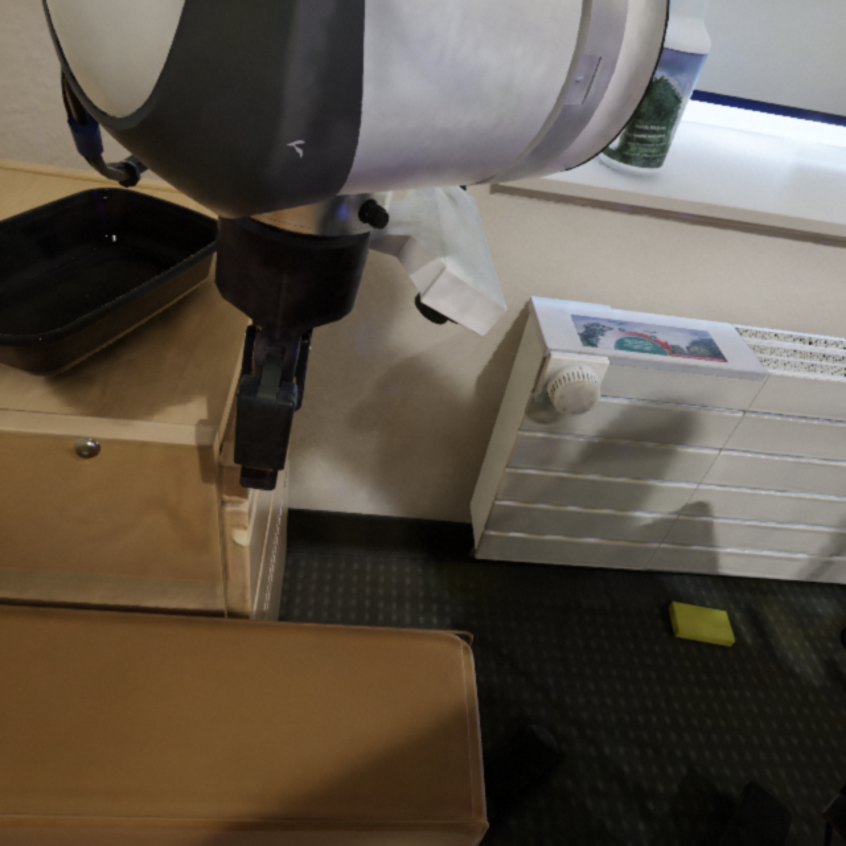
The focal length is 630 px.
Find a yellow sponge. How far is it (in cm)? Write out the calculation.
Position in the image: (684, 623)
Opposite edges: (670, 618), (732, 629)
Span in the image = sqrt((732 - 670)^2 + (629 - 618)^2) = 63 px
Real span ≈ 12.0 cm
Depth = focal length * real span / span in the image = 630 * 12.0 / 63 = 120.0 cm
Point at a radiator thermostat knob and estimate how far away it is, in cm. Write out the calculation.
Position in the image: (576, 394)
Opposite edges: (566, 364), (582, 413)
Span in the image = sqrt((582 - 566)^2 + (413 - 364)^2) = 52 px
Real span ≈ 6.6 cm
Depth = focal length * real span / span in the image = 630 * 6.6 / 52 = 80.0 cm
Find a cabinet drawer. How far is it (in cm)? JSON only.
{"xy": [238, 521], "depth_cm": 45.8}
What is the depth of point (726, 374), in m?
0.829
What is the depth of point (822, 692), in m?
1.186
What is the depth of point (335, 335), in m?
0.916
